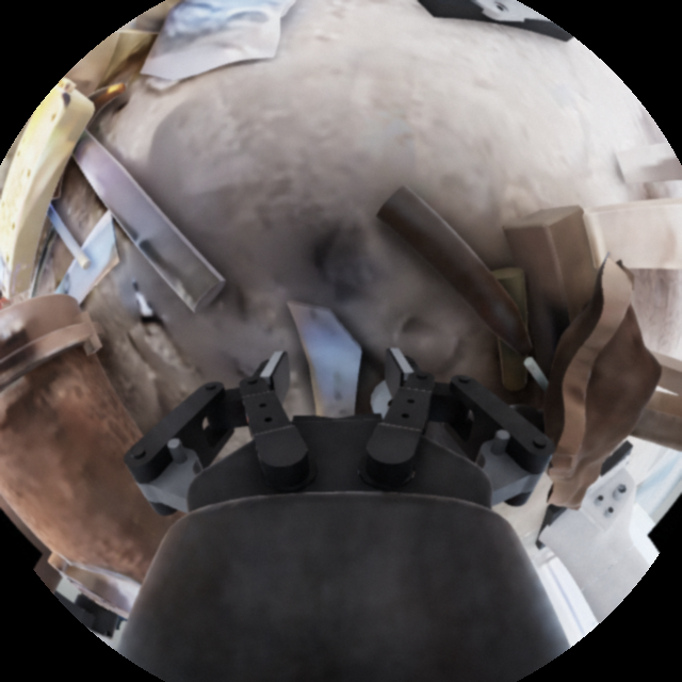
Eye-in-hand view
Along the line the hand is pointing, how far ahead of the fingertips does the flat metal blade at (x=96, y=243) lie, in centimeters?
The flat metal blade at (x=96, y=243) is 0.8 cm ahead.
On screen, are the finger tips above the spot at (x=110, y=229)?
No.
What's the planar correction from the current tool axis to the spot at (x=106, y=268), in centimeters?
In the gripper's frame, pointing the fingers straight at the spot at (x=106, y=268) calls for a shift of 17.4 cm to the left and 7.2 cm up.
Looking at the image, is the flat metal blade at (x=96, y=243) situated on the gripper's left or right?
Should be left.
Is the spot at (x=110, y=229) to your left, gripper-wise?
Yes.
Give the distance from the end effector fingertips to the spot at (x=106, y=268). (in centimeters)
Estimated at 18.8 cm.
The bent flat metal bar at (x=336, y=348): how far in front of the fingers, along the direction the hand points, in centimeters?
0.7 cm in the pointing direction.
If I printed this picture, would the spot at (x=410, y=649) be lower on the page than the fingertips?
Yes.
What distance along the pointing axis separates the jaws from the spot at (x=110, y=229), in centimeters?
0.8 cm from the fingertips.
